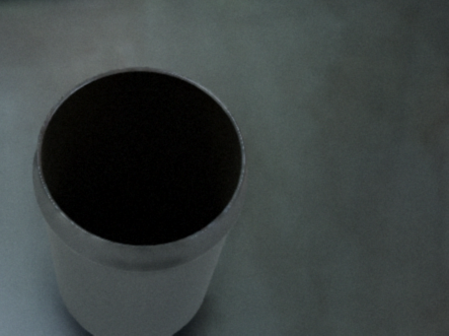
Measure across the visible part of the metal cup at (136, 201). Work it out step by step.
True size ≈ 5.4 cm
Edge pixels: (36, 201), (243, 201)
Size in pixels = 243 − 36 = 207 px
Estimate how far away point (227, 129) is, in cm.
51.5
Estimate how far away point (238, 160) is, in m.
0.511
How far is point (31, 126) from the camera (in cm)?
59.8
